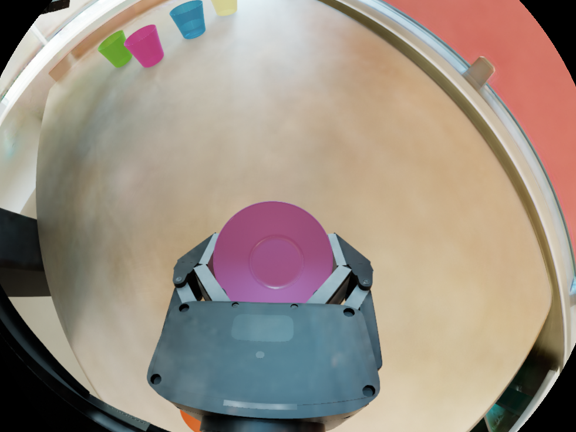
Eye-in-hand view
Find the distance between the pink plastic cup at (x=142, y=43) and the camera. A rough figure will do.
Roughly 11 inches
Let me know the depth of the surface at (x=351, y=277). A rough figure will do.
Roughly 5 inches
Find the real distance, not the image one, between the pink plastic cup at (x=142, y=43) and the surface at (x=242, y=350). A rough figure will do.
Roughly 20 inches
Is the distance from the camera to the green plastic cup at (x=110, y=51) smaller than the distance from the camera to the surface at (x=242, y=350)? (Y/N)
N
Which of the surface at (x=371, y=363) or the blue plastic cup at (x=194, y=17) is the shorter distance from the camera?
The surface at (x=371, y=363)
